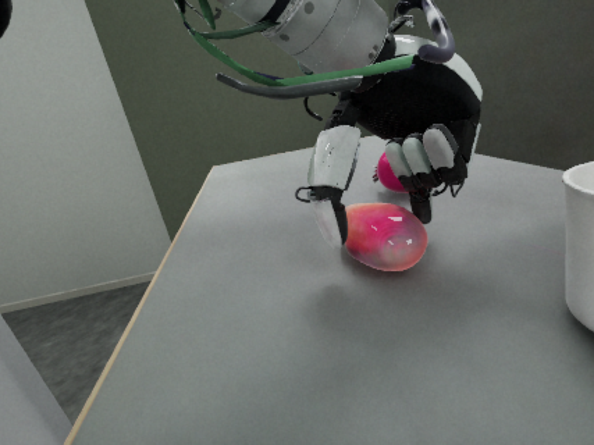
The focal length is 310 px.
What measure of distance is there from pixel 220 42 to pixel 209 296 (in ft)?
4.083

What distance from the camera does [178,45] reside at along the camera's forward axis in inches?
48.80

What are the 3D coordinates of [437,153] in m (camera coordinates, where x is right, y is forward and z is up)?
(0.104, 0.225, 0.051)

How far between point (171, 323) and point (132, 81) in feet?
4.194

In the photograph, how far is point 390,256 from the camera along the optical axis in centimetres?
26.2

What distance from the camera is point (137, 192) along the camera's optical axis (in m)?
1.931

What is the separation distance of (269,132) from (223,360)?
1272 mm

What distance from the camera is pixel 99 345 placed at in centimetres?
157.8

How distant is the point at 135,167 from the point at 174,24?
92.3 cm

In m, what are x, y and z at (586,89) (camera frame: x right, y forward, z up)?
(0.559, 0.574, 0.256)

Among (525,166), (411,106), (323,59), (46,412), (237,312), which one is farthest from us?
(46,412)

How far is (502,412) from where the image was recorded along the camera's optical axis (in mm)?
156

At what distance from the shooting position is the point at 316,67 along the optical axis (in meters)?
0.208

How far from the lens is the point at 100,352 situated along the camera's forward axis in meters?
1.526

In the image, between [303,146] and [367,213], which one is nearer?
[367,213]

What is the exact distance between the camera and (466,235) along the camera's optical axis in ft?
1.084

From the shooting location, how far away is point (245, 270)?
1.144ft

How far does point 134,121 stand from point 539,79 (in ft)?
4.446

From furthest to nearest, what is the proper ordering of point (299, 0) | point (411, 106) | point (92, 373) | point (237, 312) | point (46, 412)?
point (92, 373), point (46, 412), point (237, 312), point (411, 106), point (299, 0)

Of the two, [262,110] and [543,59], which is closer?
[543,59]

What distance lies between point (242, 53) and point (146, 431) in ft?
4.466

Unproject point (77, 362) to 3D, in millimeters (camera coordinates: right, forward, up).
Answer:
(-998, 1494, -638)
